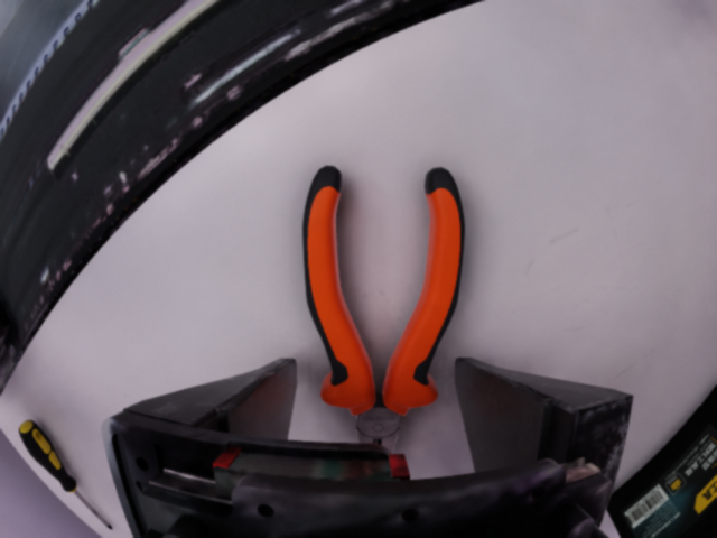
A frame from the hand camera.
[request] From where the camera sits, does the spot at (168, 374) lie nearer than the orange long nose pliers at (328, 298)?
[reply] Nope
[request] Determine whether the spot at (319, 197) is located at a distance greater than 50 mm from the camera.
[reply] Yep
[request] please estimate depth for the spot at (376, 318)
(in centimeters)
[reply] 13 cm
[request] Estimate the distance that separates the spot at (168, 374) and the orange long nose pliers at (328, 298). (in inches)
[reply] 4 in
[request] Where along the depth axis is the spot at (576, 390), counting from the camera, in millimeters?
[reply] 65 mm
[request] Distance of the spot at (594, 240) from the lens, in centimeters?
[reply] 12 cm
